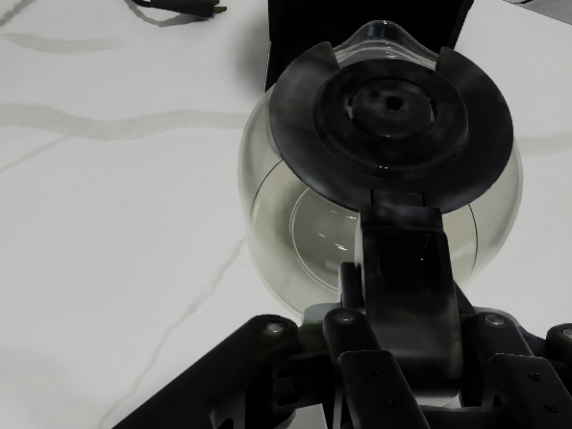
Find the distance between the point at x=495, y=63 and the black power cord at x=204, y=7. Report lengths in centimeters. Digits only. 26.7
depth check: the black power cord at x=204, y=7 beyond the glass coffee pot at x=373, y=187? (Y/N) Y
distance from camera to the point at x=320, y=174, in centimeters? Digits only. 16.3
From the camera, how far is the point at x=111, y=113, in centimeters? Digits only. 37.7
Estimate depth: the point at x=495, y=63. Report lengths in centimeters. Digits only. 40.5
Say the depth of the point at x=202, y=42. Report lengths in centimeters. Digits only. 41.9
